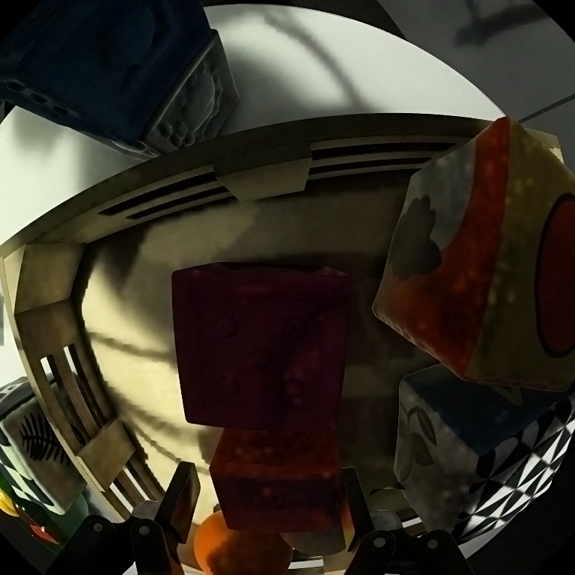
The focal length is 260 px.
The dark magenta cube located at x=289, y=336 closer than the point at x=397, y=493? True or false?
True
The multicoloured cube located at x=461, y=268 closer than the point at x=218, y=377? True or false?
True
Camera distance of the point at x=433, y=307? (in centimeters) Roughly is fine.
7
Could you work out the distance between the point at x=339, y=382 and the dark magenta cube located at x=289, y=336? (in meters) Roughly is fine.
0.02
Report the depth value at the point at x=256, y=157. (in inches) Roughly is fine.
3
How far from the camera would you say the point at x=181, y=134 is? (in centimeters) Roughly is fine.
9
